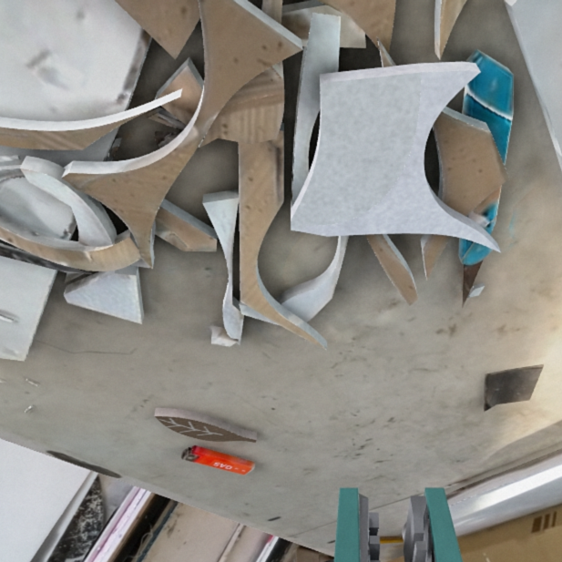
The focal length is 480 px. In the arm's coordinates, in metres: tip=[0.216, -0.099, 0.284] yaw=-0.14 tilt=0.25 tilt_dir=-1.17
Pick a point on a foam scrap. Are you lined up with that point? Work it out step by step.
Foam scrap: pixel (230, 24)
Going straight down, the gripper lands at: (311, 101)
Offset right in the picture ≈ -0.034 m
Offset up in the picture ≈ 0.045 m
Picture right, in the arm's axes = (cos(yaw), sin(yaw)) = (cos(-0.14), sin(-0.14)) = (0.990, -0.140)
Picture up, in the arm's axes = (-sin(yaw), cos(yaw)) = (0.140, 0.990)
Move = offset right · picture right + offset up · picture up = -0.034 · (0.990, -0.140) + 0.045 · (0.140, 0.990) = (-0.027, 0.049) m
New position = tip + move = (0.216, -0.099) + (-0.027, 0.049) = (0.189, -0.050) m
Length of the move = √((-0.027)² + 0.049²) = 0.056 m
Lined up (within 0.02 m)? 0.056 ≥ 0.02, so no
